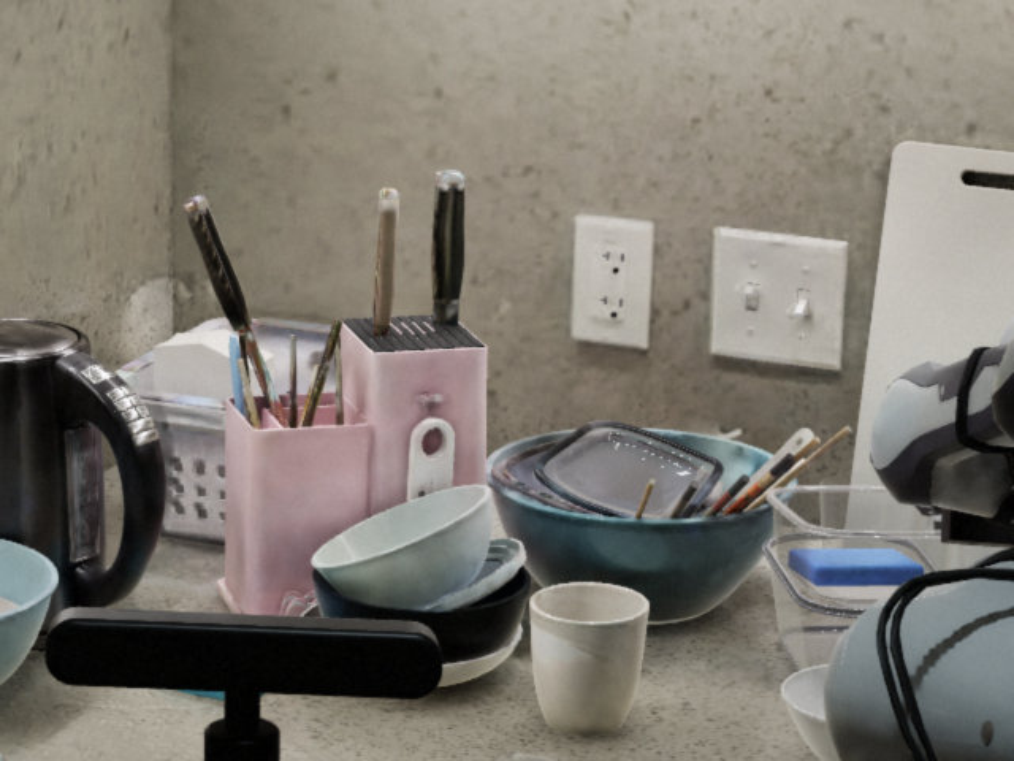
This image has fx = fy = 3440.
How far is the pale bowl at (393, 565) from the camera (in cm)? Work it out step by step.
Real span ≈ 13.0 cm
Edge pixels: (334, 586), (490, 524)
Apparent span = √((490 − 334)² + (586 − 524)²) = 168 px
Depth = focal length × real span ÷ apparent span = 3440 × 13.0 ÷ 168 = 266.2 cm
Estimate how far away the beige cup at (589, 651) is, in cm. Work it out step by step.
Real span ≈ 12.1 cm
Edge pixels: (589, 582), (589, 735)
Apparent span = 735 − 582 = 153 px
Depth = focal length × real span ÷ apparent span = 3440 × 12.1 ÷ 153 = 272.1 cm
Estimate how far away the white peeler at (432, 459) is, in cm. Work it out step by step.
Real span ≈ 3.8 cm
Edge pixels: (409, 458), (453, 461)
Apparent span = √((453 − 409)² + (461 − 458)²) = 44 px
Depth = focal length × real span ÷ apparent span = 3440 × 3.8 ÷ 44 = 297.1 cm
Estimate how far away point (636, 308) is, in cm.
309.3
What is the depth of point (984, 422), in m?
2.242
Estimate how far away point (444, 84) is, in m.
3.108
